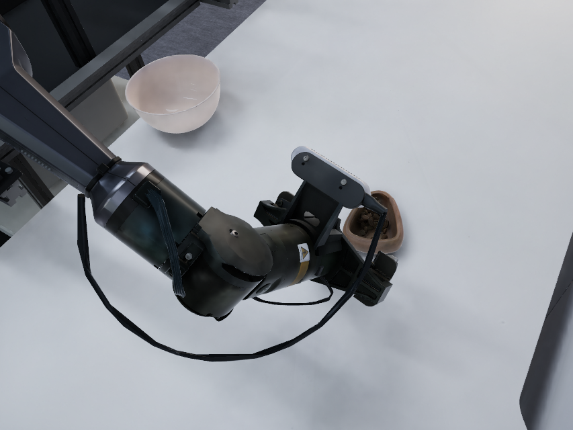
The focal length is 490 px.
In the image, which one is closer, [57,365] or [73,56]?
[57,365]

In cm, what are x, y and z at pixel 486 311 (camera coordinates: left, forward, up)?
(-23.0, 56.1, -11.1)

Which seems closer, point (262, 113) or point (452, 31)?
point (262, 113)

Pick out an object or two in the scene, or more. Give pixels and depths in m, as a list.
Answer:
- pink bowl [173,101]: 0.839 m

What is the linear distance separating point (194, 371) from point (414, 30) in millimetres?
711

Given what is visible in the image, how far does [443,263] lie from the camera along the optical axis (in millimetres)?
606

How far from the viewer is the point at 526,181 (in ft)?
2.192

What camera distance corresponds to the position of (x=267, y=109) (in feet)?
2.681

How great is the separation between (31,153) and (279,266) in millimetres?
196

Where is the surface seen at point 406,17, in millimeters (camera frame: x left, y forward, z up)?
(-228, 935, 376)

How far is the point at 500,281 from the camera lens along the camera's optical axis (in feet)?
1.910

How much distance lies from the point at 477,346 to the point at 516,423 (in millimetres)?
84

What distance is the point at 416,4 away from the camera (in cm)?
95.9

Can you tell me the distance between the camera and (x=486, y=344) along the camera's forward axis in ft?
1.766

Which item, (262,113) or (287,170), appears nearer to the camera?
(287,170)

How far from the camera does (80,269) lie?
662 millimetres

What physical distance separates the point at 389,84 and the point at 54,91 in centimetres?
55.0

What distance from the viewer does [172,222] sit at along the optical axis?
1.142 ft
